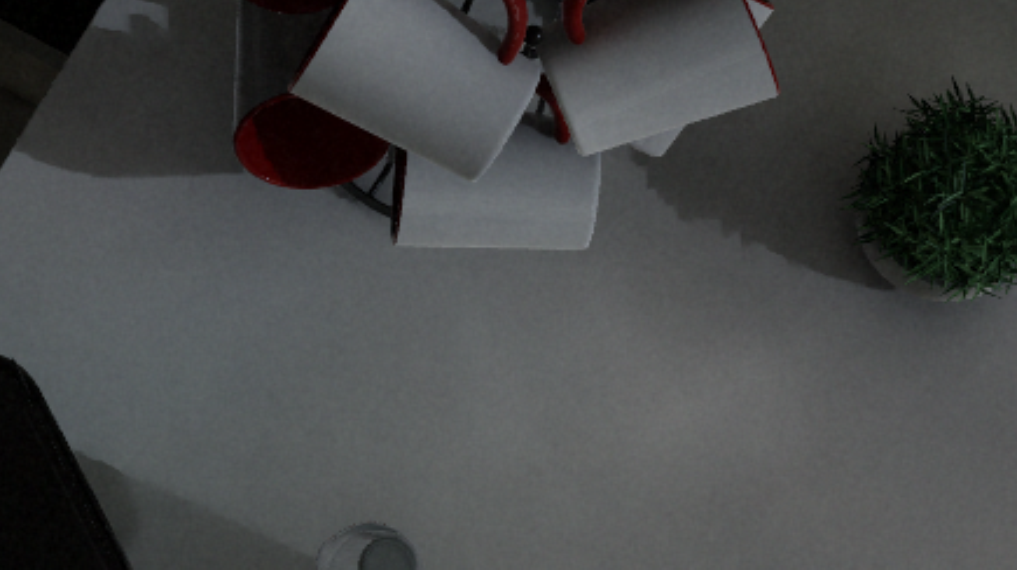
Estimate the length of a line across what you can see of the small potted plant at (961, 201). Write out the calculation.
Physical size ≈ 12.3 cm
Edge pixels: (916, 296), (1005, 111)
Size in pixels = sqrt((1005 - 916)^2 + (296 - 111)^2) = 205 px
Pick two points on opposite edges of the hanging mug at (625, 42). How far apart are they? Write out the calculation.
Physical size ≈ 11.1 cm
Edge pixels: (544, 69), (747, 2)
Size in pixels = sqrt((747 - 544)^2 + (69 - 2)^2) = 214 px
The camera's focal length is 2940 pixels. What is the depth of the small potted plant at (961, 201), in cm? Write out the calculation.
Distance = focal length * physical size / size in pixels = 2940 * 12.3 / 205 = 176.4 cm
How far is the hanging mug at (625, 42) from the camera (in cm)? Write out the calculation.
Distance = focal length * physical size / size in pixels = 2940 * 11.1 / 214 = 152.5 cm
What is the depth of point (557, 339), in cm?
177.7
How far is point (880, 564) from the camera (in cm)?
173.3
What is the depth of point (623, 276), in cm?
179.6
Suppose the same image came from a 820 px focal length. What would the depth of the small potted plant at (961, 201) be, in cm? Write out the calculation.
Distance = focal length * physical size / size in pixels = 820 * 12.3 / 205 = 49.2 cm
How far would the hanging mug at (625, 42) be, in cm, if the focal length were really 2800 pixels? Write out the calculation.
Distance = focal length * physical size / size in pixels = 2800 * 11.1 / 214 = 145.2 cm
